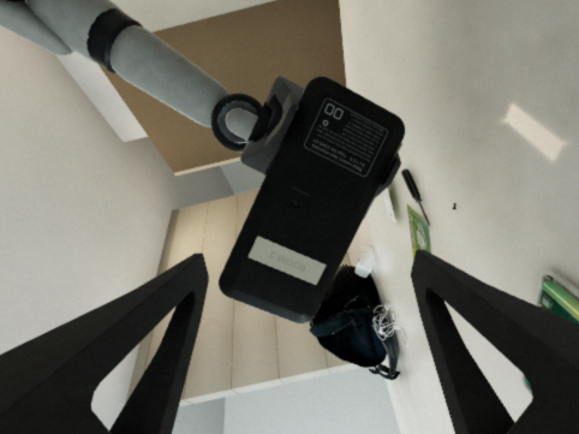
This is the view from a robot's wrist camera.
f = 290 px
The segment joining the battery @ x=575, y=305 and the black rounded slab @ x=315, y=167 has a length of 168mm.
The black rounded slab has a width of 58mm.
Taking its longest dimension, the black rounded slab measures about 126mm.
